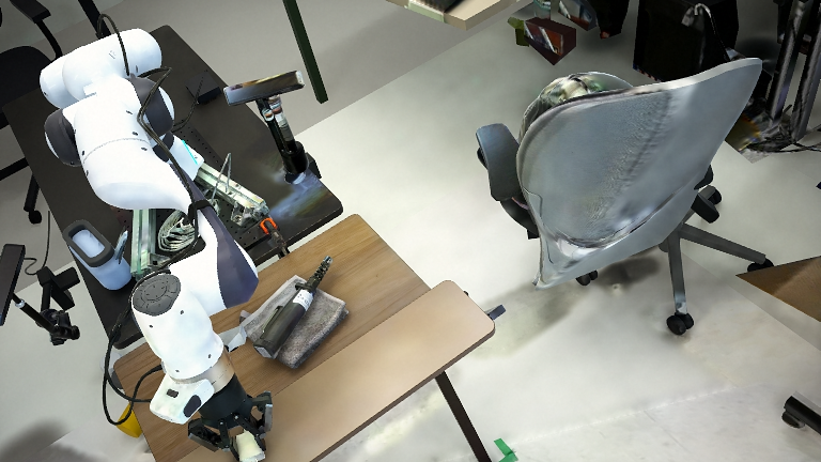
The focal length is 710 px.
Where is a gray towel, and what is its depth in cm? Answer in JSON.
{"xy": [323, 304], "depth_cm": 149.4}
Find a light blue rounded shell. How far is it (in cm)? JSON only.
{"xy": [93, 258], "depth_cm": 157.1}
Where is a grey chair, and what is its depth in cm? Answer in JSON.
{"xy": [615, 179], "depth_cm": 161.8}
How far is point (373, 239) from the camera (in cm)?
162.0
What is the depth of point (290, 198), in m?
1.751
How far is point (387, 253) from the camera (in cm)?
158.3
